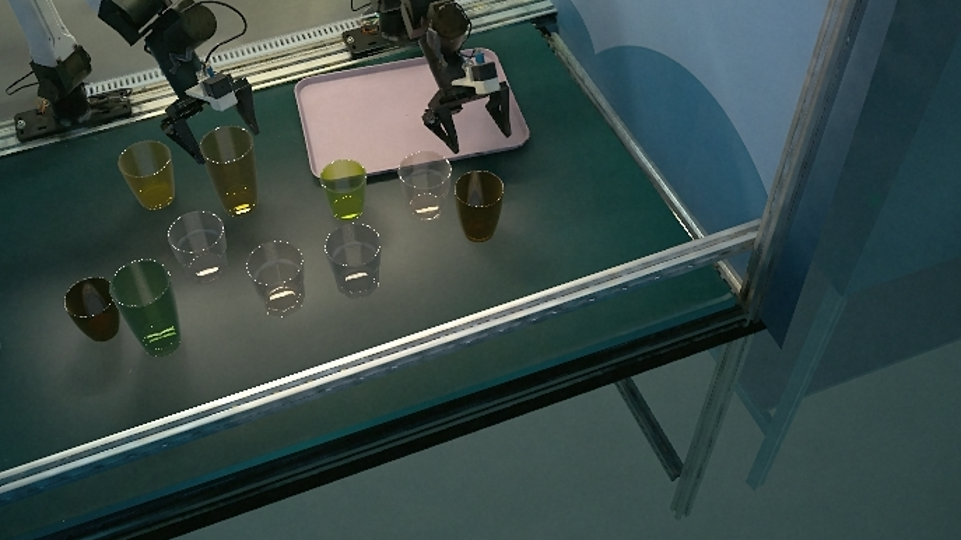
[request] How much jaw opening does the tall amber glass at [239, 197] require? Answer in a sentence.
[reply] The tall amber glass at [239, 197] measures 0.07 m across.
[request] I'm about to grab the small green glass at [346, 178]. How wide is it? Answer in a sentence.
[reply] The physical width of the small green glass at [346, 178] comes out to 0.07 m.
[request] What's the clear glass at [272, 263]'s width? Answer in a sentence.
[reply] For the clear glass at [272, 263], the width is 0.08 m.
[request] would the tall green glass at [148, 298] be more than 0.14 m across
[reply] No.
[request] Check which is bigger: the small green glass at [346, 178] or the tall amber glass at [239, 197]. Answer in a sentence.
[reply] Going by longest dimension, the larger of the small green glass at [346, 178] and the tall amber glass at [239, 197] is the tall amber glass.
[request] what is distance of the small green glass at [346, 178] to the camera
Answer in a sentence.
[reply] The camera's distance to the small green glass at [346, 178] comes out to 1.66 m.
